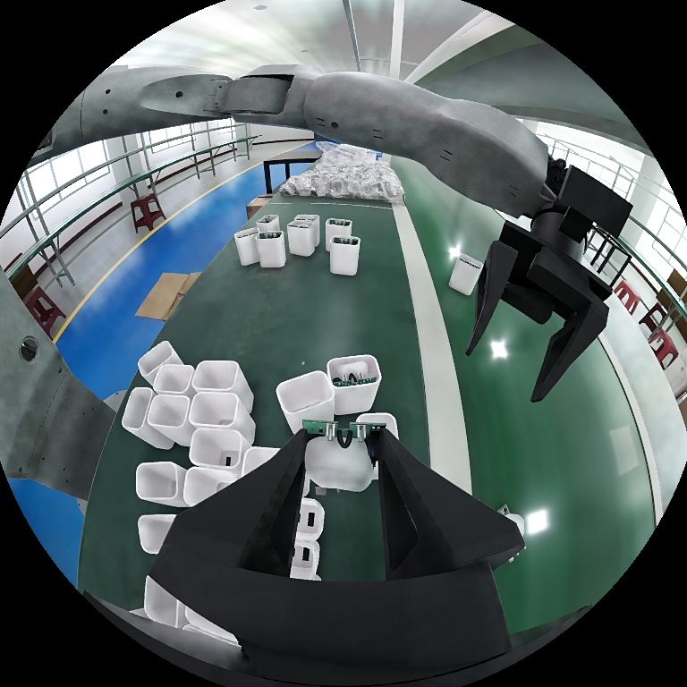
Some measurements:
<question>sideways + vertical offset from gripper axis to the white charger located at (463, 268)
[meters] No need to be exact.</question>
<answer>right by 0.18 meters, up by 0.06 meters</answer>
<question>Are the jaws nearer the empty housing located at (176, 414) or the white charger housing located at (360, 397)?</question>
<answer>the white charger housing</answer>
<question>What distance lies between the filled charger housing located at (304, 246) and the tips of the gripper (meters)? No need to be exact.</question>
<answer>0.36 meters</answer>
<question>The white charger located at (463, 268) — how far ahead of the fingertips along the approach axis (meters)? No need to be exact.</question>
<answer>0.28 meters</answer>
